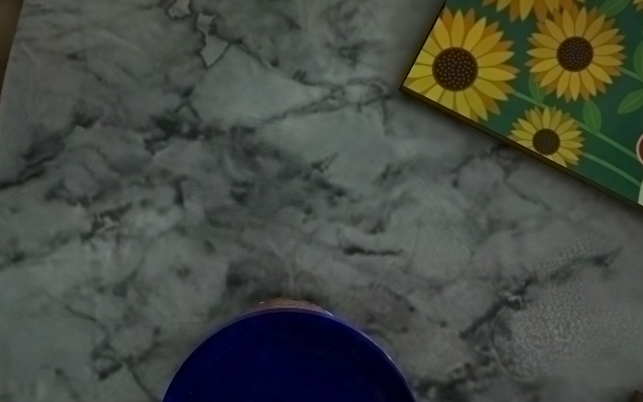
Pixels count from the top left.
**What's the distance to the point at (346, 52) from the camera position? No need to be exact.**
It's about 23 cm away.

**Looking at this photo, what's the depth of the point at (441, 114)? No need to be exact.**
The camera is 23 cm from the point at (441, 114).

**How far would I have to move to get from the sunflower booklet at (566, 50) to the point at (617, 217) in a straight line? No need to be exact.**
About 10 cm, straight-line.

